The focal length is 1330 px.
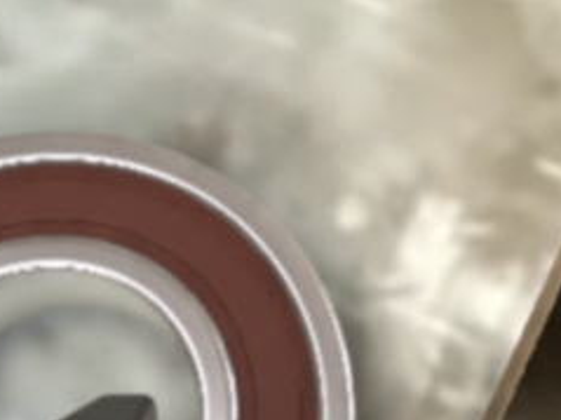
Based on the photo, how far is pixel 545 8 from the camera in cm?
27.0

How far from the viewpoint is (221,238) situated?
23.0 centimetres

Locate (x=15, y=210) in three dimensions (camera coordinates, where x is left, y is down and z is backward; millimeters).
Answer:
(45, 0, -233)

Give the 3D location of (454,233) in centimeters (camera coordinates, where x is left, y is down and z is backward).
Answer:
(-3.3, 0.5, -25.5)

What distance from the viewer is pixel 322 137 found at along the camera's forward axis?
0.862 ft

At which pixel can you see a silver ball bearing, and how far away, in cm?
(134, 231), 23.1 cm

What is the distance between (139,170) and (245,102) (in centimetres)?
3.9

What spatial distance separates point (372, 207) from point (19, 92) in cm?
7.3

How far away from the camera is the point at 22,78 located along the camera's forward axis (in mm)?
269

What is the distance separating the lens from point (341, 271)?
254 millimetres

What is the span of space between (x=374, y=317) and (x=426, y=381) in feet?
0.051

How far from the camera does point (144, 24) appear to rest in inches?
10.72

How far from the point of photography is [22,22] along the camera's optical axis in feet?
0.897

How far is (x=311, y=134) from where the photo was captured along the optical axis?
0.263 metres

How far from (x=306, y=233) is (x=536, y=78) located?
0.186 feet
